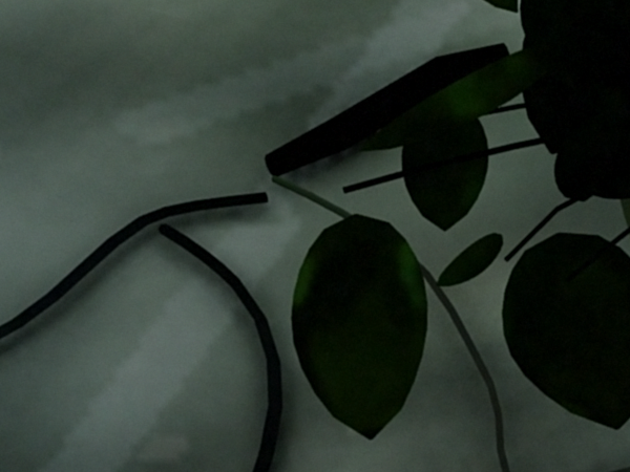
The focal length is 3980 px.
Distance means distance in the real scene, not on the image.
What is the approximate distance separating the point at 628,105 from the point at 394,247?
0.085 meters

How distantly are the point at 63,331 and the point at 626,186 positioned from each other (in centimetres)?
34.8

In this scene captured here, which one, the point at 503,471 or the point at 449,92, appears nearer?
the point at 449,92

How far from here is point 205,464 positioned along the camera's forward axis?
1.433 meters

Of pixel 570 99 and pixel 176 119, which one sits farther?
pixel 176 119

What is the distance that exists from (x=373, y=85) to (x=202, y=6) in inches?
4.71

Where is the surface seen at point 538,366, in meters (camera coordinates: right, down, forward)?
(0.069, 0.040, 1.225)

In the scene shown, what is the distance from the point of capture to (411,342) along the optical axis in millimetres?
1245

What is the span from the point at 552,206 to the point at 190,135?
0.175 metres

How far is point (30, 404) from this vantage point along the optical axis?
1487 millimetres

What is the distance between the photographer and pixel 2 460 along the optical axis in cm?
145.7

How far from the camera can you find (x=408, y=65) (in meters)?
1.667

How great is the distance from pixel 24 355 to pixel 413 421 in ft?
0.554

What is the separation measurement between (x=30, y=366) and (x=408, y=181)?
0.246 m

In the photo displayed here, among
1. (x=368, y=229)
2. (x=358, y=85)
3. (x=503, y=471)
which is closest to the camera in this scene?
(x=368, y=229)

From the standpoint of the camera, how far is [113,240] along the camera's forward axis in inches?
61.56

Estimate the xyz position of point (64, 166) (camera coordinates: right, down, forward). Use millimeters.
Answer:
(-103, -29, 1640)

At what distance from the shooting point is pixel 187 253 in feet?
5.130

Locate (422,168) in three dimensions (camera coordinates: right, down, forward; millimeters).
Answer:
(34, -21, 1254)

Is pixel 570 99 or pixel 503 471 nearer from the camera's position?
pixel 570 99

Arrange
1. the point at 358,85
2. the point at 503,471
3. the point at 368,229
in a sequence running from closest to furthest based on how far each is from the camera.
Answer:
the point at 368,229
the point at 503,471
the point at 358,85

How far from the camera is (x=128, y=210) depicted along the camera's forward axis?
160.0cm

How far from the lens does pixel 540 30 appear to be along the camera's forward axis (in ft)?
3.975
